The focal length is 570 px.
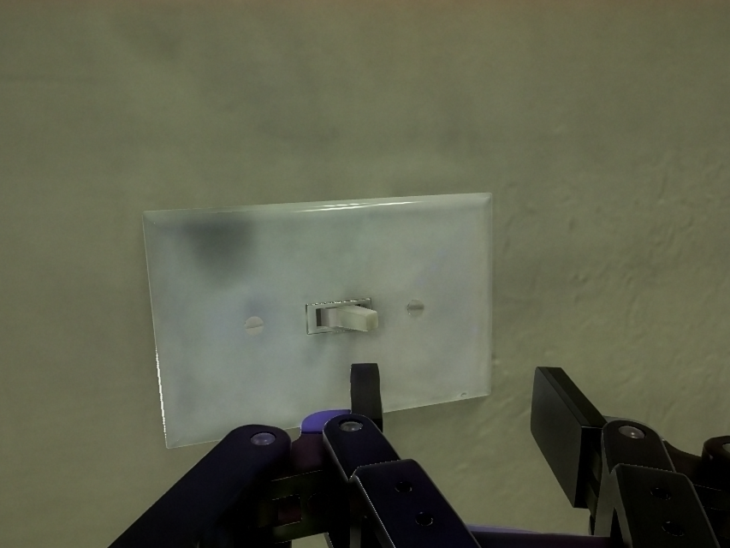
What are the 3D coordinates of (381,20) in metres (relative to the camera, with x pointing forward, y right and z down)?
(0.195, 0.005, -0.087)

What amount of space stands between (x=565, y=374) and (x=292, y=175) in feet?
0.352

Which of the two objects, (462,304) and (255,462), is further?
(462,304)

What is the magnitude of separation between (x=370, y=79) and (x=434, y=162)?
0.125 ft

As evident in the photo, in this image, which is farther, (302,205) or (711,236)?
(711,236)

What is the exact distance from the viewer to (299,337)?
0.199m

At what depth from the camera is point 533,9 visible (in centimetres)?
21.3

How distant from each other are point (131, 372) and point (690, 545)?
0.535ft

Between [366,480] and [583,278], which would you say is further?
[583,278]

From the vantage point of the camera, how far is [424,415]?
22.8 cm

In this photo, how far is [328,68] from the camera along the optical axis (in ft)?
0.628

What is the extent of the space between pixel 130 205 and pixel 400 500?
133 millimetres

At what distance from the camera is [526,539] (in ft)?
0.301

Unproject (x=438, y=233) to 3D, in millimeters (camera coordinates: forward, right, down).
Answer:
(209, 27, -15)

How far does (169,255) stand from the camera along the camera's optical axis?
179 mm

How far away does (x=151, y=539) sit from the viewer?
85 millimetres

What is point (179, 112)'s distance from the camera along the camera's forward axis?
0.178 m

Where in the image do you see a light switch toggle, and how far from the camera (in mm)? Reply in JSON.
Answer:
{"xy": [364, 321], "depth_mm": 193}
